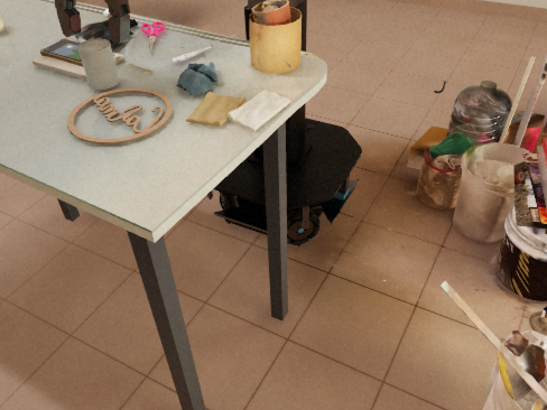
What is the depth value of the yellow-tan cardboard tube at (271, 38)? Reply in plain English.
Close to 105 cm.

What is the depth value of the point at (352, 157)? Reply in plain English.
Close to 179 cm.

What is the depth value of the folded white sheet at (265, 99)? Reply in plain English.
Close to 100 cm.

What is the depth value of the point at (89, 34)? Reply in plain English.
Close to 125 cm.

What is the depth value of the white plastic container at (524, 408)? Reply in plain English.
Close to 127 cm.

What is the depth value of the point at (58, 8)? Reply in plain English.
Close to 102 cm.

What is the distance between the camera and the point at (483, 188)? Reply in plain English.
Looks like 166 cm.

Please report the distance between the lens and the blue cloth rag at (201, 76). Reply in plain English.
About 106 cm.

